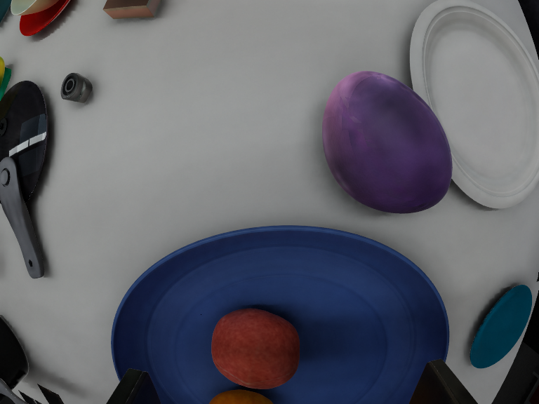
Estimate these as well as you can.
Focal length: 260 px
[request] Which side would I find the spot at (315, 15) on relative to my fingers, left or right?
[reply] right
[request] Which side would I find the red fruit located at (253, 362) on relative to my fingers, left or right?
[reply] left
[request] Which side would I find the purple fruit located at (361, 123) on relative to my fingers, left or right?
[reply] right
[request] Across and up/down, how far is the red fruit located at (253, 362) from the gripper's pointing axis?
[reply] left: 1.4 cm and down: 3.1 cm
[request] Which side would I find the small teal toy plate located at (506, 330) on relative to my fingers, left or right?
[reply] right
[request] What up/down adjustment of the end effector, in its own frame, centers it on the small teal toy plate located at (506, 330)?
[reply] down: 9.2 cm
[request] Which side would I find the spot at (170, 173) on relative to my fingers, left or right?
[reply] left
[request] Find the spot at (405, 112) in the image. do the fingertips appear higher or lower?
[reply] lower
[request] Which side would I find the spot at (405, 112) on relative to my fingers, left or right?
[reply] right
